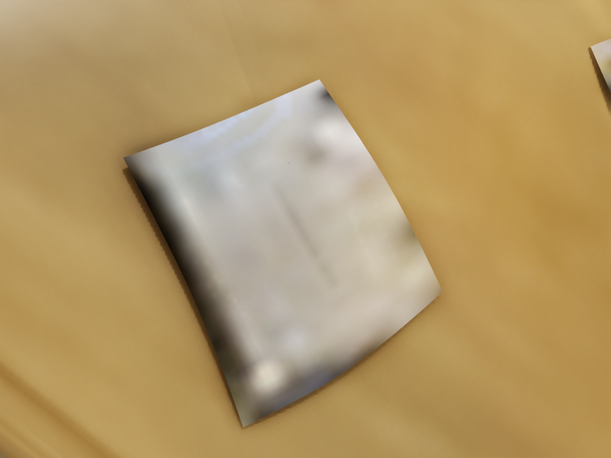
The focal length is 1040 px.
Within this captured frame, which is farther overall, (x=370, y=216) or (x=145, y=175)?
(x=370, y=216)

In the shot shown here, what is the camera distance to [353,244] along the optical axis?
33.8cm

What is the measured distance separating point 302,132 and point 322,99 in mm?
14

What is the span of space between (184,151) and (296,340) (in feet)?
0.228

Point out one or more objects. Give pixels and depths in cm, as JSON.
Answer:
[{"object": "silvery sachet", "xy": [319, 229], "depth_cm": 33.4}]

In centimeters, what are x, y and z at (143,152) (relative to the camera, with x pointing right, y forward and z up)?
(-5.0, 32.1, 2.4)

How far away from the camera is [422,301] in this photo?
0.345m

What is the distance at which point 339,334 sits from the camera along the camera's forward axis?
0.331 meters

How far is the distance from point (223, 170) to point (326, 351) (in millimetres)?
66

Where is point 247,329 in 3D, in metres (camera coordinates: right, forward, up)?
(-0.018, 0.322, -0.031)

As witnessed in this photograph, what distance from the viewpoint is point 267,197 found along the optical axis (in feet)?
1.084

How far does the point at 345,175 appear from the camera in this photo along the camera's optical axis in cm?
34.1

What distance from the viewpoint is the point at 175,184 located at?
32.1 centimetres

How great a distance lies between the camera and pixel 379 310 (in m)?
0.337

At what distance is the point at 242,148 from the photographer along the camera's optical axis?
0.331 m

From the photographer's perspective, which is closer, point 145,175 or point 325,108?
point 145,175
